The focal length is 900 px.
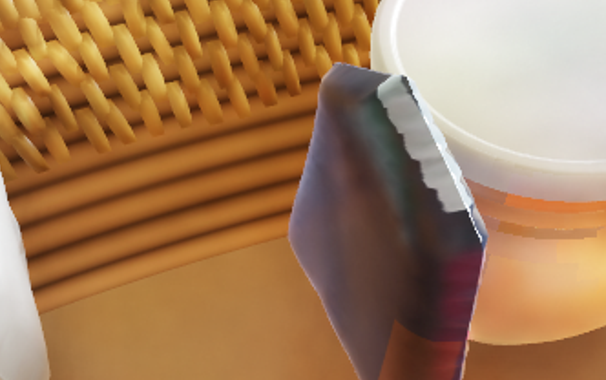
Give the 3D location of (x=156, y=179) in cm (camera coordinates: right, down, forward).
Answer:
(-4.3, -0.3, 26.2)

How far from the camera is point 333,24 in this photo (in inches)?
10.04

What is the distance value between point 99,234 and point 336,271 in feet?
0.337

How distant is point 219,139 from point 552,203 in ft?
0.380

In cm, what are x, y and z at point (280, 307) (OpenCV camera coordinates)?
(-0.6, 3.3, 25.0)

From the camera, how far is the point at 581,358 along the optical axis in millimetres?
237

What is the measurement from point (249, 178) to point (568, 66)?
11.3cm

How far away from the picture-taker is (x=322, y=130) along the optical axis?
6.53 inches

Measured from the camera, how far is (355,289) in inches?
6.87

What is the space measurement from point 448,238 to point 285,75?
13.7 cm

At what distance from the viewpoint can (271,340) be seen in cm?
24.3

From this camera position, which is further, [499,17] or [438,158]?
[499,17]

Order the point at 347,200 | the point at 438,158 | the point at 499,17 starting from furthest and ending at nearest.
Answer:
the point at 499,17, the point at 347,200, the point at 438,158

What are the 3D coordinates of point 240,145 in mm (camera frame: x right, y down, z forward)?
(-18, -13, 266)

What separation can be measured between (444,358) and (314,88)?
0.134 meters

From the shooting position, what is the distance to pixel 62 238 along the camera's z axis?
25.9 centimetres

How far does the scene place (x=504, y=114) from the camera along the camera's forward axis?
0.176 metres

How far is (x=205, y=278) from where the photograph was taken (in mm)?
257

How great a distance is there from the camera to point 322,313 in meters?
0.248

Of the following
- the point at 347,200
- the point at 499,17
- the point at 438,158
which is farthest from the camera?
the point at 499,17

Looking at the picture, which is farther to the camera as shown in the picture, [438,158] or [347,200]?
[347,200]

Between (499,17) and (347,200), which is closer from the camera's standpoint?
(347,200)

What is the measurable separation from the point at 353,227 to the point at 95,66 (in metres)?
0.106
